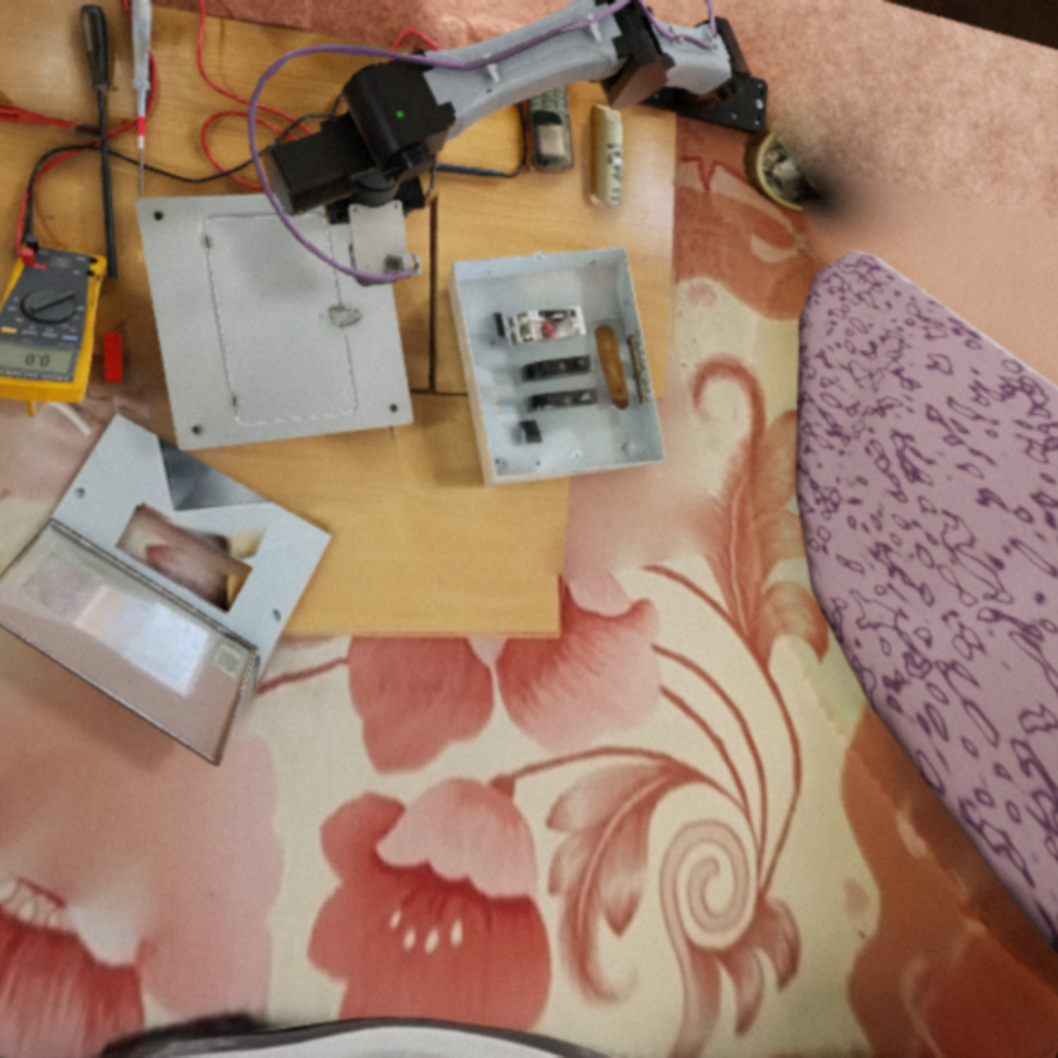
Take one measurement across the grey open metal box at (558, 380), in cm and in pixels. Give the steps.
Physical size ≈ 26.4 cm
Opposite edges: (534, 251), (576, 475)
Size in the image = √((576 - 534)² + (475 - 251)²) = 228 px
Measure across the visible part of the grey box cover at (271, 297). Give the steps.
Physical size ≈ 26.4 cm
Opposite edges: (255, 192), (294, 436)
Size in the image = √((294 - 255)² + (436 - 192)²) = 247 px
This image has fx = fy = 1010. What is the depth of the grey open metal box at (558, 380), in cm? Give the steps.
Depth = focal length · physical size / size in the image = 1010 · 26.4 / 228 = 116.9 cm
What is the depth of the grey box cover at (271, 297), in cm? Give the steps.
Depth = focal length · physical size / size in the image = 1010 · 26.4 / 247 = 108.0 cm
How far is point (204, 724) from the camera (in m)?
1.044
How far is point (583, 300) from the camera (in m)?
1.265
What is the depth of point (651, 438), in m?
1.267
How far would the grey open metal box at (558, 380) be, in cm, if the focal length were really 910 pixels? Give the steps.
Depth = focal length · physical size / size in the image = 910 · 26.4 / 228 = 105.4 cm
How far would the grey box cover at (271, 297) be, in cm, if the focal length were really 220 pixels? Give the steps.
Depth = focal length · physical size / size in the image = 220 · 26.4 / 247 = 23.5 cm
